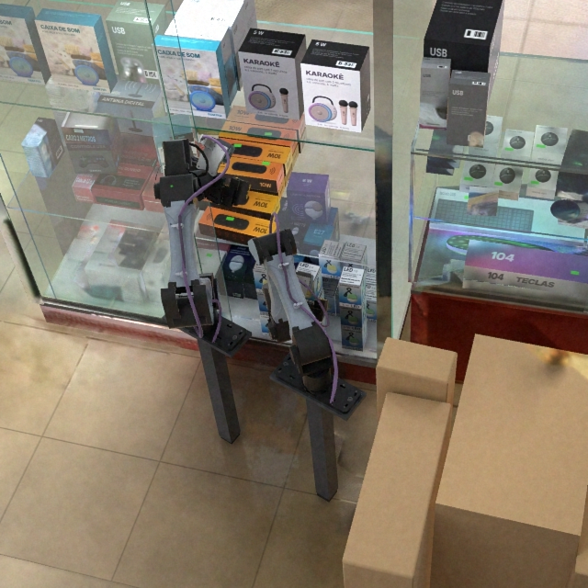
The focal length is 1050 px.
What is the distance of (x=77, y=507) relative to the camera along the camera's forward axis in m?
2.760

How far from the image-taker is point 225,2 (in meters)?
2.371

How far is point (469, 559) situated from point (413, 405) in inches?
12.30

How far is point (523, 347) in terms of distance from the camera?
6.904 ft

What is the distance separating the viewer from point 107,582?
262.0cm

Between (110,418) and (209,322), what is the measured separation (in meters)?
0.915

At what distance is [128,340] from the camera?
310.6cm

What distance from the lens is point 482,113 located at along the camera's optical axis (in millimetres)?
2224

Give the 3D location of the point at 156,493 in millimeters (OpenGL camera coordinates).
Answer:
(-363, -528, -2770)

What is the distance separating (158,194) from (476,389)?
747 mm

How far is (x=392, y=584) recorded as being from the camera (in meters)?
1.874

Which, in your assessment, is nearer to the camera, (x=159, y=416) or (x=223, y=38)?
(x=223, y=38)

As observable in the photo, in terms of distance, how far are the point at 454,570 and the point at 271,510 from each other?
737 mm

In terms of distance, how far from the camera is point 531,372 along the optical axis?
6.774ft

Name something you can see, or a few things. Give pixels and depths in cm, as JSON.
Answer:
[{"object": "white karaoke speaker box", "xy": [327, 91], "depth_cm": 226.7}, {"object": "glass panel", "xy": [181, 104], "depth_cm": 232.5}]

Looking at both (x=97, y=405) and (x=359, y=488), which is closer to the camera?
(x=359, y=488)

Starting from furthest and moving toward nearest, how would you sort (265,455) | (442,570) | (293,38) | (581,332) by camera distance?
(265,455)
(581,332)
(293,38)
(442,570)

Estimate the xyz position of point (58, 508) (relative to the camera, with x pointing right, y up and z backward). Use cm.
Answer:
(-62.1, -56.5, -276.2)
